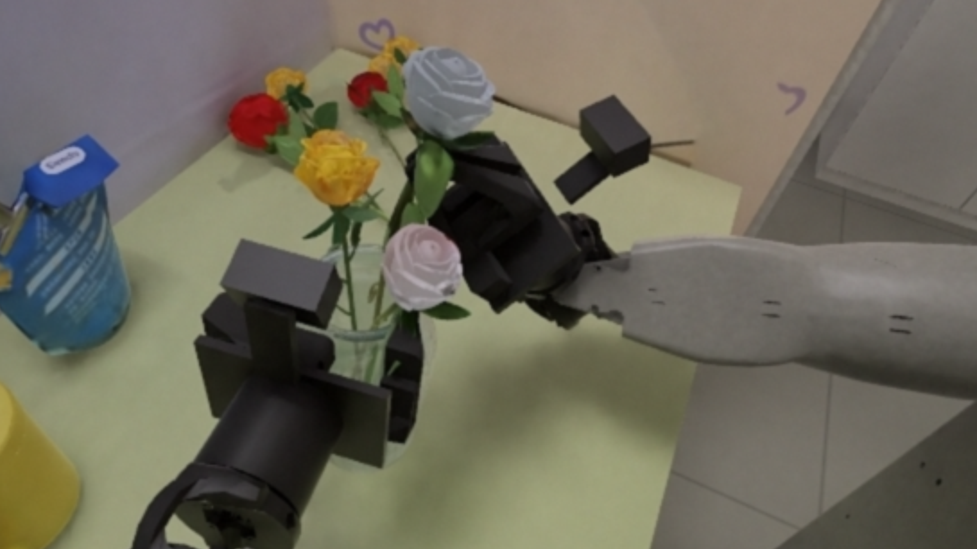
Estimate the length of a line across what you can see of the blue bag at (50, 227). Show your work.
Real size ≈ 16.5 cm
Edges: (44, 159), (61, 353)
Size in the image = √((61 − 44)² + (353 − 159)²) = 195 px
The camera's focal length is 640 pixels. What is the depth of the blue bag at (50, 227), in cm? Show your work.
Depth = focal length × real size ÷ size in the image = 640 × 16.5 ÷ 195 = 54.2 cm
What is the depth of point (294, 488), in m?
0.287
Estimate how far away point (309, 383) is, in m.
0.314
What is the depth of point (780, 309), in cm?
43.3
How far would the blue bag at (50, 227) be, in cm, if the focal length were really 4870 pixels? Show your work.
Depth = focal length × real size ÷ size in the image = 4870 × 16.5 ÷ 195 = 412.1 cm
